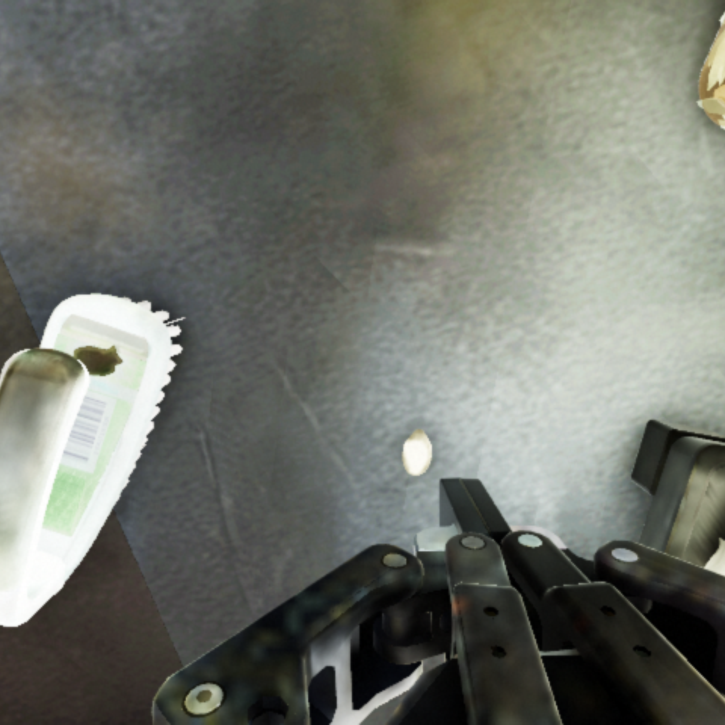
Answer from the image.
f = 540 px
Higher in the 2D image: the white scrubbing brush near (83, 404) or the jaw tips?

The white scrubbing brush near (83, 404)

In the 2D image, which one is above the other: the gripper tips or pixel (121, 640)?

The gripper tips

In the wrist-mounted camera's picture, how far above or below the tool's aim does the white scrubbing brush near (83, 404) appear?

Up: 2.8 centimeters

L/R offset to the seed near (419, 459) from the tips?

Left: 0.7 centimeters

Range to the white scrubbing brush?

17.7 centimeters

